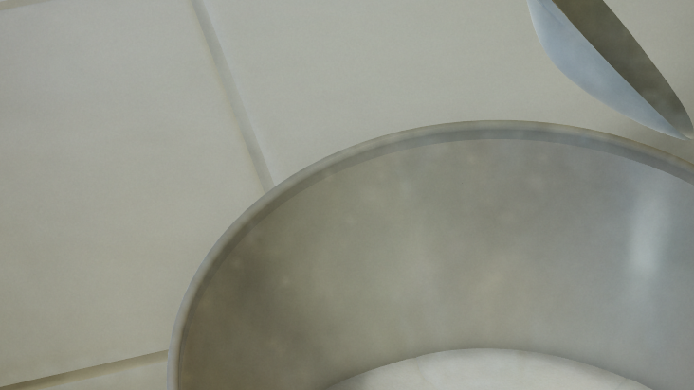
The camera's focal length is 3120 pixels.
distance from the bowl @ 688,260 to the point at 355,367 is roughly 2.7 in
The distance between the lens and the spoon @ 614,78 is 19.7 in.
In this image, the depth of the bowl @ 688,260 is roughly 23.4 in.
